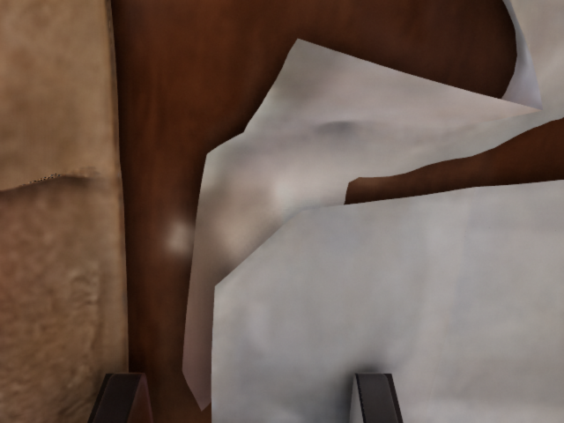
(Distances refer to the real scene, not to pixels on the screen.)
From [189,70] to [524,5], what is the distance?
54 millimetres

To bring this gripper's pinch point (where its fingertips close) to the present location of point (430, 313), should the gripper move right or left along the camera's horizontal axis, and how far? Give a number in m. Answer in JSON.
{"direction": "right", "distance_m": 0.035}

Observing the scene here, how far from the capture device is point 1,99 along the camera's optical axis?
3.04 inches

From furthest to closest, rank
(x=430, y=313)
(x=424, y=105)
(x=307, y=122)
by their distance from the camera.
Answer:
(x=430, y=313)
(x=307, y=122)
(x=424, y=105)

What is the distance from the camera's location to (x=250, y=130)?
0.318 ft

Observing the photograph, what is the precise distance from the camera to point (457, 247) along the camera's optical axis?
0.108 metres

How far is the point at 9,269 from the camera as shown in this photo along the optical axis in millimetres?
99

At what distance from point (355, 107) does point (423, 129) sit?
1.4 cm

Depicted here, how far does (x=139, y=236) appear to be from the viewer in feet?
0.368

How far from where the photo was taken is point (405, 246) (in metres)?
0.106

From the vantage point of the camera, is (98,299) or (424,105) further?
(98,299)

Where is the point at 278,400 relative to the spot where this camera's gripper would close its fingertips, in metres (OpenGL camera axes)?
(0.005, 0.002, 0.007)

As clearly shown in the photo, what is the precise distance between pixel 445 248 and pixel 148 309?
6.0 cm

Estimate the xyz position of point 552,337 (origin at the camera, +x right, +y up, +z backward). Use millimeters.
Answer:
(55, -25, -119)

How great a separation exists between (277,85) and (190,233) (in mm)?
40

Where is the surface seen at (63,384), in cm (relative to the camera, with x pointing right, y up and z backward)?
(-4.3, -3.4, -11.6)

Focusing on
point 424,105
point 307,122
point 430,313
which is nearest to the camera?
point 424,105

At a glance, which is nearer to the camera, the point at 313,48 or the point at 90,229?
the point at 313,48

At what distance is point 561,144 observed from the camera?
0.114 meters

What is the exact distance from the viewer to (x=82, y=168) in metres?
0.090

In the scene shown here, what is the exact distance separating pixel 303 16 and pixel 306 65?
0.073 feet

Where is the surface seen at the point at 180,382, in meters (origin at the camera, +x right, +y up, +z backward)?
(-0.023, -0.038, -0.130)

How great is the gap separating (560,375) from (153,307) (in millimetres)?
87

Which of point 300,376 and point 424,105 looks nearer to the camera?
point 424,105

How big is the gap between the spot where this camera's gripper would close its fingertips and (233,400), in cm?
1.0

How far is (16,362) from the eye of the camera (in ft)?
0.352
